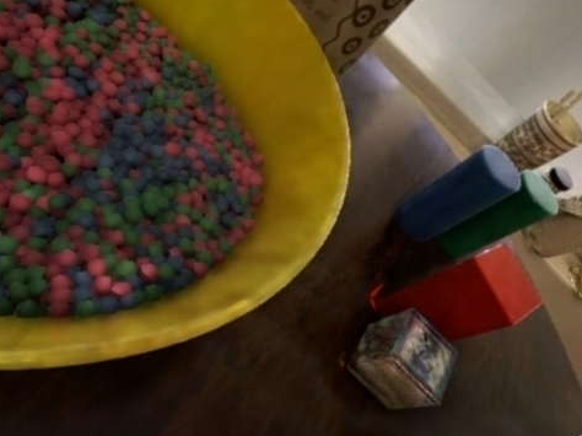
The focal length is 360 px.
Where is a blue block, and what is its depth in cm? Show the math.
Location: (473, 176)
Endpoints: (443, 175), (470, 216)
Size in pixels = √((470 - 443)² + (216 - 175)²) = 49 px
True size ≈ 2.7 cm
Distance from the camera = focal length · true size / size in pixels = 360 · 2.7 / 49 = 19.8 cm
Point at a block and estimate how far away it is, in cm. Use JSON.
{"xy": [403, 354], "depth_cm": 14.4}
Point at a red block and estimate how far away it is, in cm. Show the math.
Location: (481, 296)
Endpoints: (443, 270), (473, 336)
Size in pixels = √((473 - 443)² + (336 - 270)²) = 72 px
True size ≈ 3.0 cm
Distance from the camera = focal length · true size / size in pixels = 360 · 3.0 / 72 = 15.0 cm
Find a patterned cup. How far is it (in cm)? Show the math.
Location: (517, 146)
Endpoints: (524, 120), (556, 158)
Size in pixels = √((556 - 524)² + (158 - 120)²) = 50 px
True size ≈ 7.8 cm
Distance from the camera = focal length · true size / size in pixels = 360 · 7.8 / 50 = 56.2 cm
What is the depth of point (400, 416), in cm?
16.8
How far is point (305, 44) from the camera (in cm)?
13.7
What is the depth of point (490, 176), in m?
0.175
